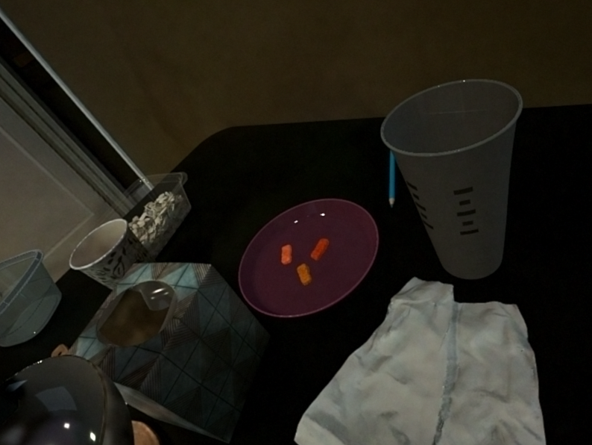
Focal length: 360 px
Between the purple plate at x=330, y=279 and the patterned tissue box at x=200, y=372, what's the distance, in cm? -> I'd say 17.9 centimeters.
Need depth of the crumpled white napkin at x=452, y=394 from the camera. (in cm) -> Depth: 28.9 centimeters.
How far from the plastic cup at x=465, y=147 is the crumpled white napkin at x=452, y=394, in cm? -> My estimate is 19.5 centimeters.
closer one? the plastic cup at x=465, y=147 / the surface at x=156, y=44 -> The plastic cup at x=465, y=147, it seems.
